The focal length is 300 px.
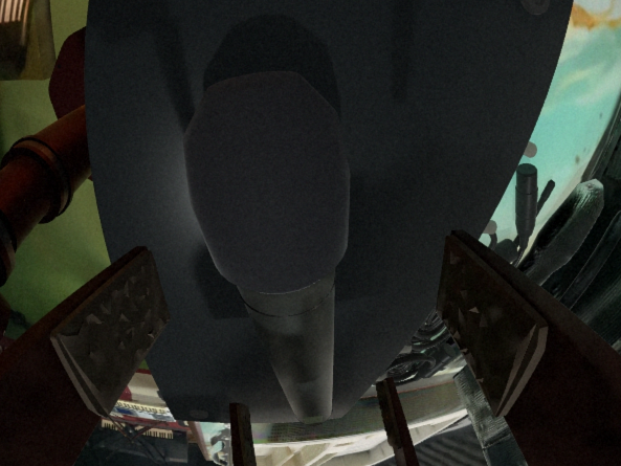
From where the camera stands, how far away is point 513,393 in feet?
0.12

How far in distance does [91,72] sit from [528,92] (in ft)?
0.66

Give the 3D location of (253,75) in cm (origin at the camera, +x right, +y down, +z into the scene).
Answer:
(-1.5, -4.3, 7.2)

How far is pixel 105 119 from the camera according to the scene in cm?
9.5

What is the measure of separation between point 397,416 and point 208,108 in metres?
0.16

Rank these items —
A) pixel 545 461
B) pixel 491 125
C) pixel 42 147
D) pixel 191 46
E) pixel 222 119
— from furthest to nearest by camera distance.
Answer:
1. pixel 42 147
2. pixel 491 125
3. pixel 191 46
4. pixel 222 119
5. pixel 545 461

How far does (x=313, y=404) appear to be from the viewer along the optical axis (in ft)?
0.64

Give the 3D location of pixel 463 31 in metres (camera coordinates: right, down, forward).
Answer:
(0.066, -0.085, 0.095)

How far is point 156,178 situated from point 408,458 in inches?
7.10

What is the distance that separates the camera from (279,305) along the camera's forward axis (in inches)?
4.17

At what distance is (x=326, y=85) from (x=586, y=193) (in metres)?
0.28

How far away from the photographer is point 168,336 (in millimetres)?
184

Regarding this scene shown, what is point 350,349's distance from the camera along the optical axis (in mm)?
227

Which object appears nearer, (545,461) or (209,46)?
(545,461)

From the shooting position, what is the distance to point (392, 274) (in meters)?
0.18

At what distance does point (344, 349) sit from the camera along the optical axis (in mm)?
225

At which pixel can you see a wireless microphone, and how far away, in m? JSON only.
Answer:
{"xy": [296, 212], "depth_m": 0.076}

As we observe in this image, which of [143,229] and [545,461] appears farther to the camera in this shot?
[143,229]
